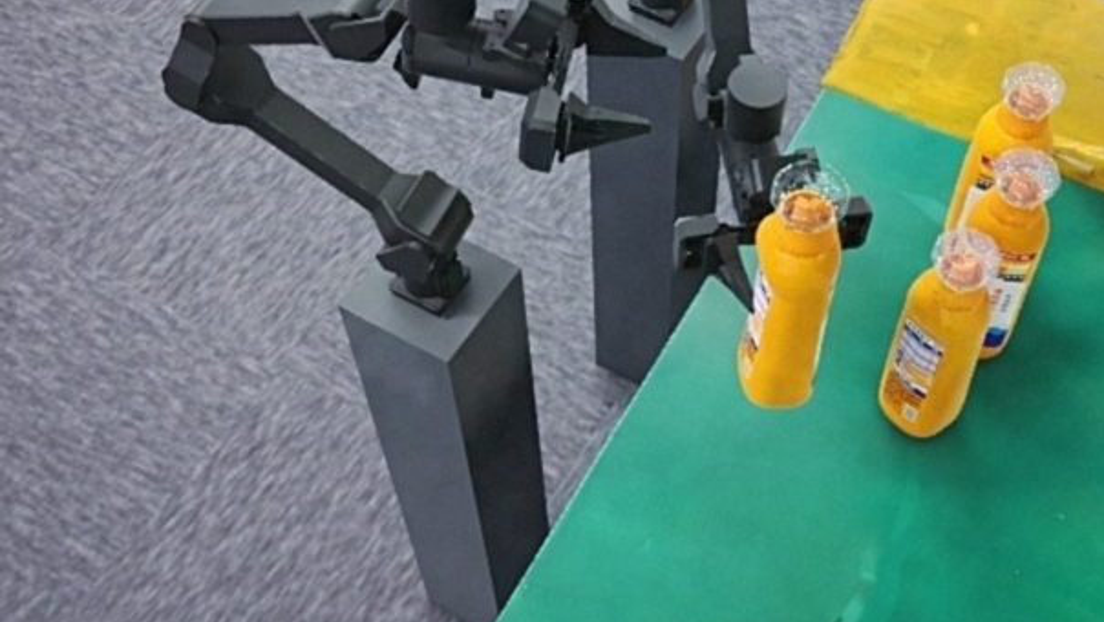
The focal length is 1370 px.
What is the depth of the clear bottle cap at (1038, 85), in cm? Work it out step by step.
Actual size ≈ 6.5 cm
Opposite edges: (1005, 103), (1059, 75)
Size in pixels = sqrt((1059 - 1005)^2 + (103 - 75)^2) = 61 px
Distance = focal length * actual size / size in pixels = 1370 * 6.5 / 61 = 146.0 cm
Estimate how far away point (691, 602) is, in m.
1.391
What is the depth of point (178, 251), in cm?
250.4
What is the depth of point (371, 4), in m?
1.124
